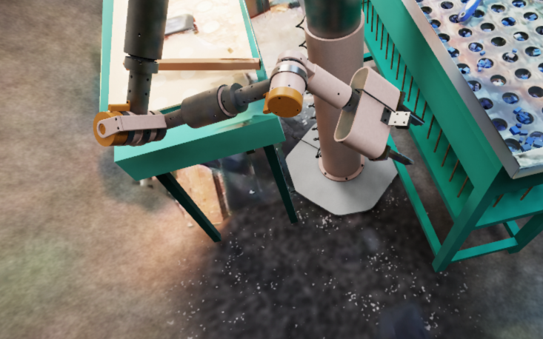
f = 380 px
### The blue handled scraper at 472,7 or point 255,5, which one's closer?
the blue handled scraper at 472,7

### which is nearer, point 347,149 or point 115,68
point 115,68

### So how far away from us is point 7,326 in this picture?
about 1.70 m

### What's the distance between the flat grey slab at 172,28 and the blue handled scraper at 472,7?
about 0.82 m

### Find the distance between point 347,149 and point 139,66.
about 1.01 m

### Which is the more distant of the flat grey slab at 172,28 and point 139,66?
the flat grey slab at 172,28

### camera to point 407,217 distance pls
about 1.60 m

